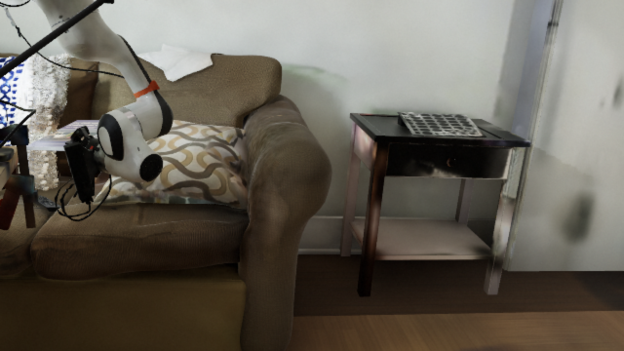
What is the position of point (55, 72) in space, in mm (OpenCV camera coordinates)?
(-845, -338, 1836)

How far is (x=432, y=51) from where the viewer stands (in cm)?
243.0

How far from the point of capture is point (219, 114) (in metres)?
2.012

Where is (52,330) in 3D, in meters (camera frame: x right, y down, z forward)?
(-0.733, 0.436, 1.573)

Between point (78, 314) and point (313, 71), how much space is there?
1.335 metres

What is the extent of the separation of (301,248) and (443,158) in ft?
2.700

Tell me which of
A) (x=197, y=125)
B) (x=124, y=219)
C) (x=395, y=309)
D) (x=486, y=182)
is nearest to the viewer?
(x=124, y=219)

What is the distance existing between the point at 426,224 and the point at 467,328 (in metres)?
0.614

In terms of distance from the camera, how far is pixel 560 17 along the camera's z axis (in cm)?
225.4

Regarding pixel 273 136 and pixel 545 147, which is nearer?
pixel 273 136

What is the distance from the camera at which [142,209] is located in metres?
1.657

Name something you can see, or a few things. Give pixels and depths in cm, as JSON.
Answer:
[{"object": "patterned panel", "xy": [431, 127], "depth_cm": 216.8}, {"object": "white cloth", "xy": [176, 60], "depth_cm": 207.8}]

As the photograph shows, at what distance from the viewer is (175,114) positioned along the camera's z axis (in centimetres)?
200.7

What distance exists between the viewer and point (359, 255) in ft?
8.581

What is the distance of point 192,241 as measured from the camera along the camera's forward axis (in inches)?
58.49

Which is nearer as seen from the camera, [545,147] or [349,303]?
[349,303]

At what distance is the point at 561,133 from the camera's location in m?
2.412

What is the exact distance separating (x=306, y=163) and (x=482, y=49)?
52.51 inches
